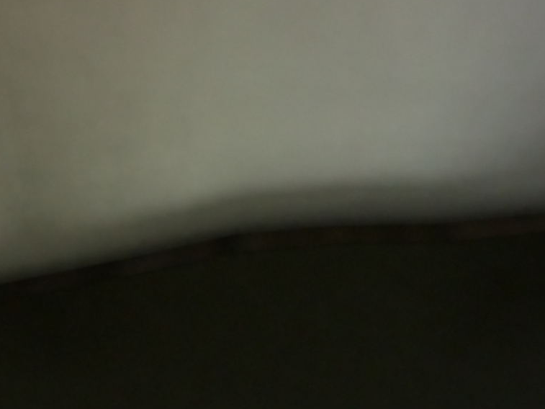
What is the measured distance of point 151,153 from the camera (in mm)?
62

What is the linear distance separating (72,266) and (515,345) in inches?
2.38

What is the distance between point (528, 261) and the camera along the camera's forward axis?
6.9 cm

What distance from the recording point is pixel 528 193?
0.226 ft

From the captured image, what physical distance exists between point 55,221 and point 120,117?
1.7cm

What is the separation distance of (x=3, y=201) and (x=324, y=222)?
0.125 ft

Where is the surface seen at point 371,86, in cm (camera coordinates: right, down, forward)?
(1.0, -1.2, 6.0)

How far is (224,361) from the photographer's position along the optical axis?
76 mm

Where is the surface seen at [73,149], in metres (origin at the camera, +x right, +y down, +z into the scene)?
(-0.022, -0.006, 0.061)

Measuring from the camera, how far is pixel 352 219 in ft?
0.227

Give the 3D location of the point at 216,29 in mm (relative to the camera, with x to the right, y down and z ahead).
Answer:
(-6, -17, 55)

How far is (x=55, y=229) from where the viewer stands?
6.7cm

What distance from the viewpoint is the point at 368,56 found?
2.28 inches

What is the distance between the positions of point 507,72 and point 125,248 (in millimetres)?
47

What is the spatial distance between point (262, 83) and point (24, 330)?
0.044 m

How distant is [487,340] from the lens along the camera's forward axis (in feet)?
0.251

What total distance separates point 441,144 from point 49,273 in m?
0.050

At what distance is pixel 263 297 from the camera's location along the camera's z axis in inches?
2.73
